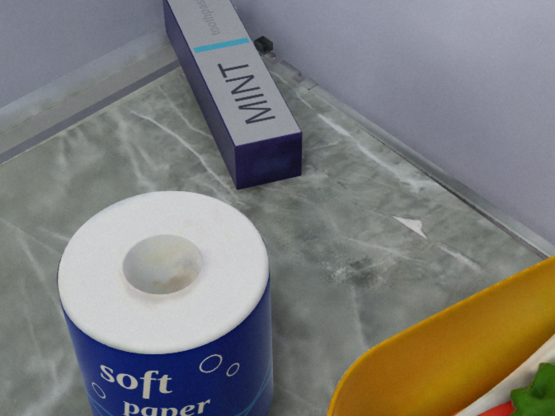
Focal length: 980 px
Question: Which one's further back, the paper roll at pixel x=195, y=359 or the spot at pixel x=29, y=61?
Answer: spot at pixel x=29, y=61

Question: Find the depth of the spot at pixel x=187, y=127. I need it in centimetres. Roughly is fine. Number only.
Answer: 71

Question: If you measured from the camera, would the spot at pixel x=74, y=161 or the spot at pixel x=30, y=409 be closer?
Answer: spot at pixel x=30, y=409

Question: Please give distance of the spot at pixel x=215, y=218 from the paper roll at pixel x=195, y=359. I need it in centimetres. Roughly is fine. Number only.
Answer: 8

Question: depth of the spot at pixel x=344, y=213
I need it in centimetres. Roughly is fine. Number only.
Answer: 66

Question: Estimate how far from the lens the spot at pixel x=463, y=292 is. I need it in centimetres. Roughly is fine. Number only.
Answer: 61

